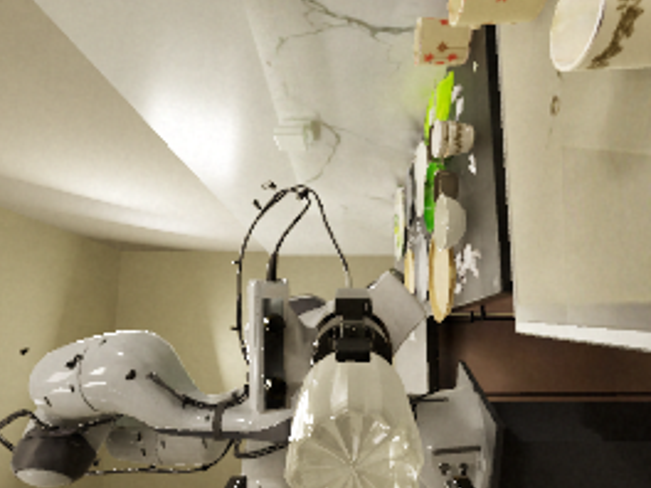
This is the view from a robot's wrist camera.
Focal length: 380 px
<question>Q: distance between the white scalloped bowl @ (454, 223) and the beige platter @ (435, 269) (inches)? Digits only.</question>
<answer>12.0</answer>
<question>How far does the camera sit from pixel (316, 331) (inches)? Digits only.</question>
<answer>15.5</answer>
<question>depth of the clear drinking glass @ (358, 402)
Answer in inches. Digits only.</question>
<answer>6.9</answer>
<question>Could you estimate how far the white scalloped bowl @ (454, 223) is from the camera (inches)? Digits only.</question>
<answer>28.0</answer>
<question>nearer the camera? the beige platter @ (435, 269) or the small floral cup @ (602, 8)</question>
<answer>small floral cup</answer>
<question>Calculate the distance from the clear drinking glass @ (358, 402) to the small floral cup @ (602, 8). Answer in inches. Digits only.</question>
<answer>11.0</answer>
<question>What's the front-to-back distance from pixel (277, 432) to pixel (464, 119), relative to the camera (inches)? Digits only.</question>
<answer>11.7</answer>
